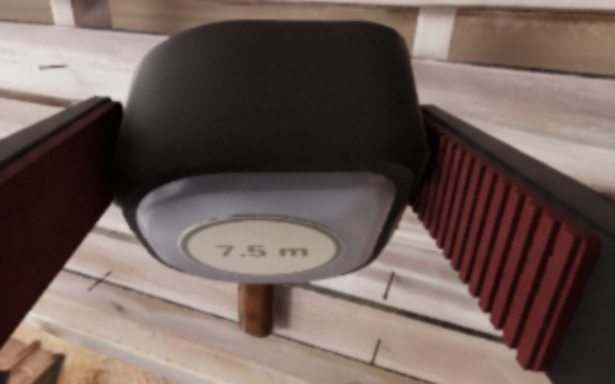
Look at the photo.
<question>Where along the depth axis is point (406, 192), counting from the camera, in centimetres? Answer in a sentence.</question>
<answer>The photo places point (406, 192) at a depth of 9.9 cm.</answer>
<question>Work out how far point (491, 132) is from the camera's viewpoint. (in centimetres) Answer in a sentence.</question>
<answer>From where the picture was taken, point (491, 132) is about 30.6 cm away.</answer>
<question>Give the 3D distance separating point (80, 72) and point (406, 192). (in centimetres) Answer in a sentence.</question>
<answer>The distance from point (80, 72) to point (406, 192) is 39.7 cm.</answer>
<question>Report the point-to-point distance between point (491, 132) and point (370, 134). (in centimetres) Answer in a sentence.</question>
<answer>Going straight from point (491, 132) to point (370, 134) covers 24.8 cm.</answer>
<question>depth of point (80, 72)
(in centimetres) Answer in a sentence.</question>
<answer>In this image, the depth of point (80, 72) is roughly 39.8 cm.</answer>
